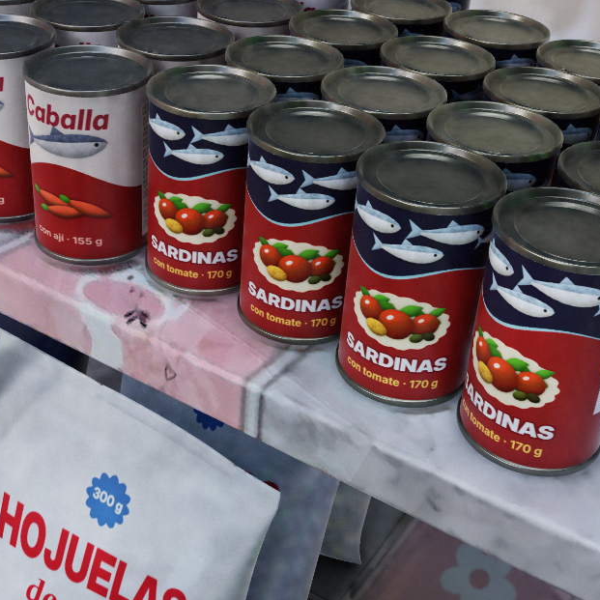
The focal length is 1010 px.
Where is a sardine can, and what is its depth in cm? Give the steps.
Position in the image: (550, 393)
Opposite edges: (508, 469), (586, 191)
Span in pixels = √((586 − 508)² + (469 − 191)²) = 289 px
True span ≈ 10.3 cm
Distance = focal length × true span ÷ span in pixels = 1010 × 10.3 ÷ 289 = 36.0 cm
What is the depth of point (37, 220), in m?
0.47
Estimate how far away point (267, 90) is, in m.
0.43
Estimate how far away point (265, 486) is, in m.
0.55
